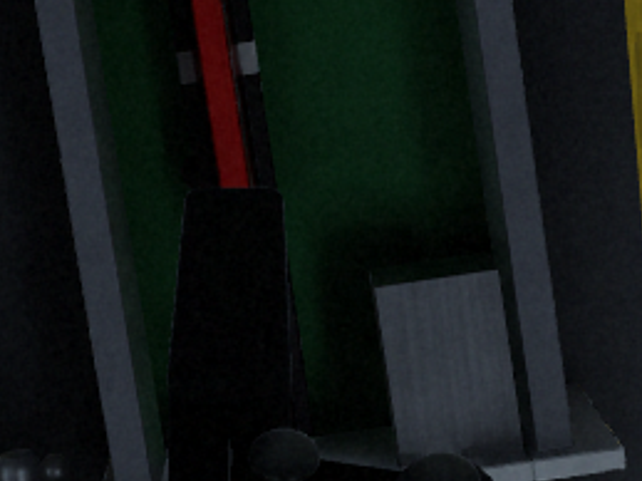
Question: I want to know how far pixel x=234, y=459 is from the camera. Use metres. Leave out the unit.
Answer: 0.128

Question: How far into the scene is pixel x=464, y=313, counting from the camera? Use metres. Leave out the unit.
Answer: 0.262

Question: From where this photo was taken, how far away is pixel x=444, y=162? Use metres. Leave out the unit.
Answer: 0.281

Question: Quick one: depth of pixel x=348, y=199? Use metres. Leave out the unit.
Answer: 0.282

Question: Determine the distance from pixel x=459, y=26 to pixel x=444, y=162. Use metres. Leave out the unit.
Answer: 0.020

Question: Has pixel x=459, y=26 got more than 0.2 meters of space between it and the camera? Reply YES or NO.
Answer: YES

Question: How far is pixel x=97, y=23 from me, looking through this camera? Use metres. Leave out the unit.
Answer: 0.277

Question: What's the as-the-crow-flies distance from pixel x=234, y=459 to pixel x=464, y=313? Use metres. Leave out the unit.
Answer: 0.137

